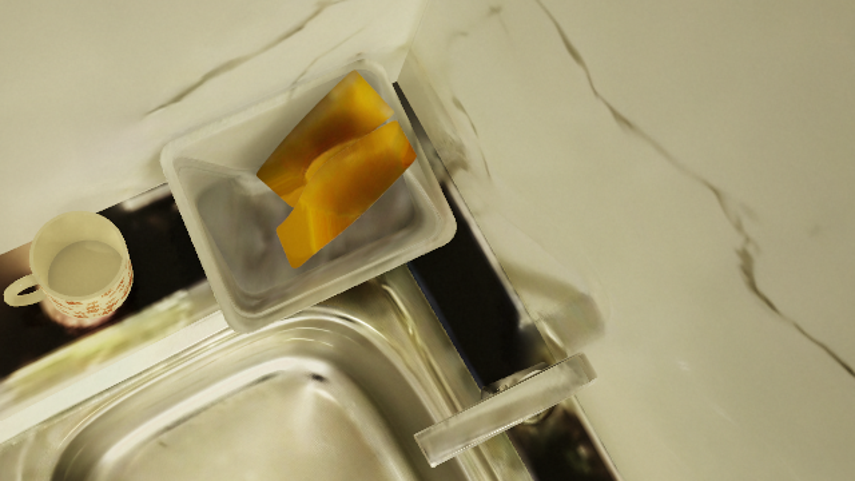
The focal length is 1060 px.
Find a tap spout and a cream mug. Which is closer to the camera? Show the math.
Tap spout: at (490, 413), depth ≈ 77.3 cm
Cream mug: at (79, 267), depth ≈ 97.6 cm
Depths: 77.3 < 97.6
Answer: tap spout
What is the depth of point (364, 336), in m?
1.040
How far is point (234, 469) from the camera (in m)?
1.138
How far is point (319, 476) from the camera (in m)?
1.154
